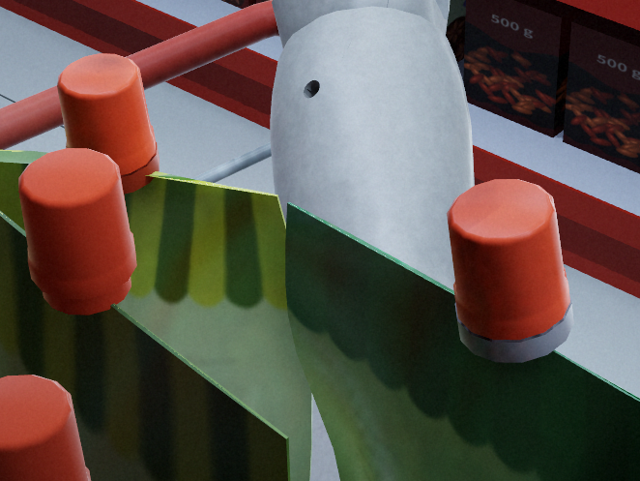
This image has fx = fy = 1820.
Q1. Does point (570, 369) appear deeper in the image than point (487, 97)?
A1. nope

Q2. What's the straight distance from the dark green pouch located at (456, 472) over to point (140, 350)?
A2. 2.3 inches

Q3. what is distance of the dark green pouch located at (456, 472) to the camera
A3. 12.2 inches

